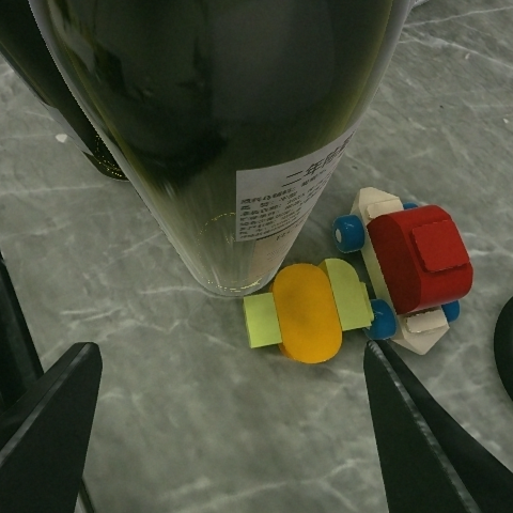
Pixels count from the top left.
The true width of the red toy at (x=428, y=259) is 4.9 cm.
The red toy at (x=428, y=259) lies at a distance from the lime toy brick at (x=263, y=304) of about 9.8 cm.
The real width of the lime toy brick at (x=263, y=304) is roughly 2.0 cm.
